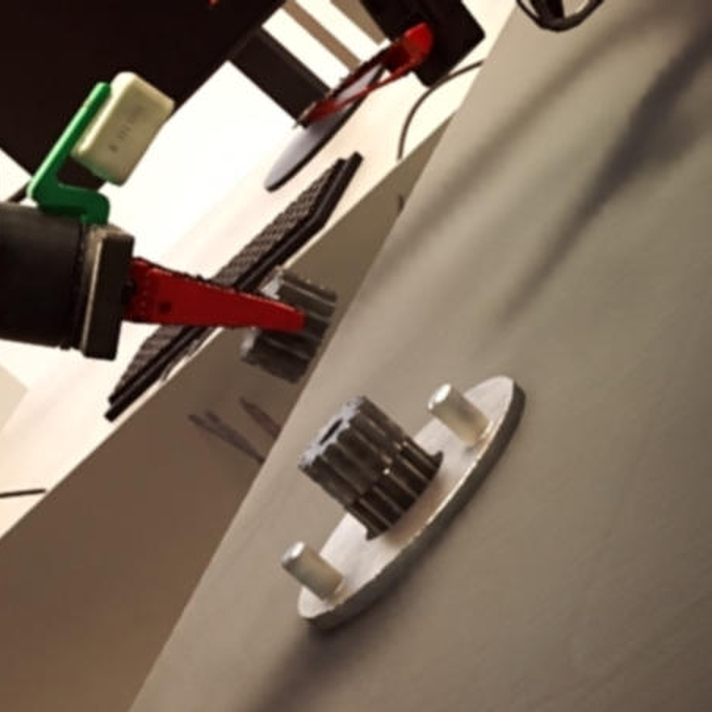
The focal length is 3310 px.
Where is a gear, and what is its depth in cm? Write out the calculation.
Location: (352, 436)
Edges: (321, 486), (384, 413)
Apparent span = sqrt((384 - 321)^2 + (486 - 413)^2) = 96 px
Real span: about 4.2 cm
Depth = focal length * real span / apparent span = 3310 * 4.2 / 96 = 144.8 cm
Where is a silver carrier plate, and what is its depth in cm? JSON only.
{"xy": [351, 558], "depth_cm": 143.9}
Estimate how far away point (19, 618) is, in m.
3.008
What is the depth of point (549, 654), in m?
1.142
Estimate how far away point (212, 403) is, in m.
2.794
